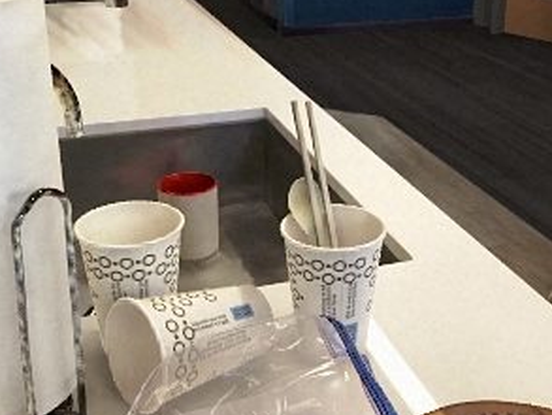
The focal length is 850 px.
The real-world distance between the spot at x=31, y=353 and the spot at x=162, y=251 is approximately 14 centimeters.
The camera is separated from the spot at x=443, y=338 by 76 centimeters.
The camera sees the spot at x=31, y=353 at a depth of 59 centimeters.
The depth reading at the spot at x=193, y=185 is 129 centimeters.
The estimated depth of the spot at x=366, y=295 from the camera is 70 centimeters.
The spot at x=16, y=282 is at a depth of 54 centimeters.
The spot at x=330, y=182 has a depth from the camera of 112 centimeters.
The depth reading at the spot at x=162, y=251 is 70 centimeters.
